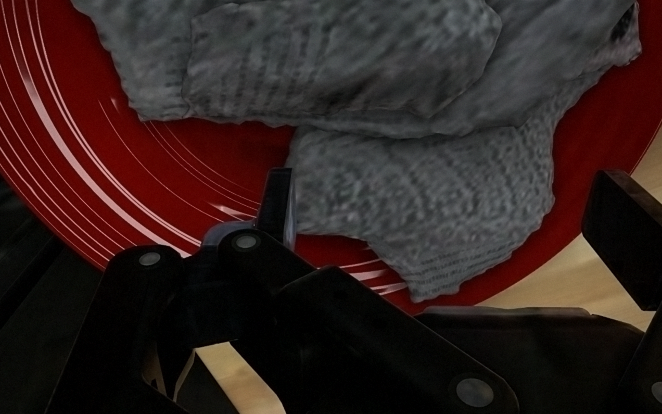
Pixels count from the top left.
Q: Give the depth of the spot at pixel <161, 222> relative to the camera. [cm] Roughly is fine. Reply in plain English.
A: In this image, the depth of the spot at pixel <161, 222> is roughly 23 cm.
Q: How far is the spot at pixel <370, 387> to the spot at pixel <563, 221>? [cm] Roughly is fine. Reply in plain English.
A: The direct distance between the spot at pixel <370, 387> and the spot at pixel <563, 221> works out to 17 cm.
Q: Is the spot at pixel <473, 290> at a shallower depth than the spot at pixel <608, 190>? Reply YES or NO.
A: NO
